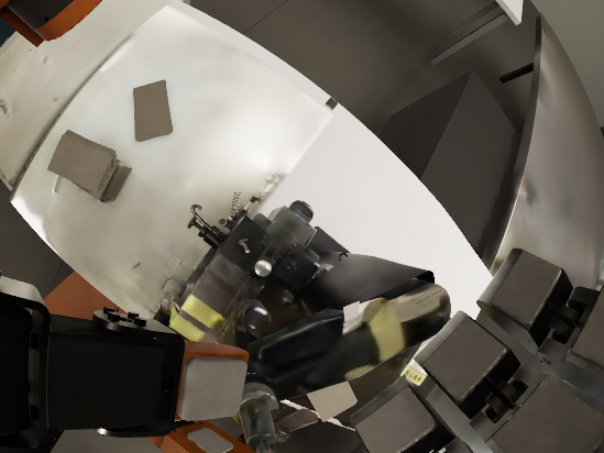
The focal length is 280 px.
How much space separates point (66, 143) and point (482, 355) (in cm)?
52.7

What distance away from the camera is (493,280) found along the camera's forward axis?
94 mm

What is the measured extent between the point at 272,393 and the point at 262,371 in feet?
0.07

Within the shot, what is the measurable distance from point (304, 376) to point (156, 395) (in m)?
0.14

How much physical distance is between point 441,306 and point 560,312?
0.474 ft

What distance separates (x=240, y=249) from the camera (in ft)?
1.04

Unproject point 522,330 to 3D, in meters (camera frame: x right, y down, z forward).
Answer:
(0.082, 0.037, 0.074)

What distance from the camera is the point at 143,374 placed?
6.1 centimetres

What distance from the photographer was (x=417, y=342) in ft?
0.68

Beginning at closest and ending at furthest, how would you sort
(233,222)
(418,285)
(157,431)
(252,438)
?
1. (157,431)
2. (252,438)
3. (418,285)
4. (233,222)

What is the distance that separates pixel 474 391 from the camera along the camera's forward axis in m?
0.07

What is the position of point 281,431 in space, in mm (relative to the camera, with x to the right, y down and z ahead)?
(-11, 132, 143)

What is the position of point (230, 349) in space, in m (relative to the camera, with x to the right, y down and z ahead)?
(-0.026, 0.046, 0.094)

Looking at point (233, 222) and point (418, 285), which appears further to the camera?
point (233, 222)

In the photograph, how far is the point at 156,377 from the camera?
0.07 meters

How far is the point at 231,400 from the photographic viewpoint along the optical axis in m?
0.08

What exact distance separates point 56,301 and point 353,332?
102.4cm

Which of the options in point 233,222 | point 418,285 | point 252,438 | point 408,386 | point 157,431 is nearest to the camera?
point 157,431

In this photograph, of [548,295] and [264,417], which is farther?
[264,417]

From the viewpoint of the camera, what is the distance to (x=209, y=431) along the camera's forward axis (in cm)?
34.4

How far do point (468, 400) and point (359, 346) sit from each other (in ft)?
0.41

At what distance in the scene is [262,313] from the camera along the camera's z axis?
0.860ft

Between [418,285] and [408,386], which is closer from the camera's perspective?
[408,386]
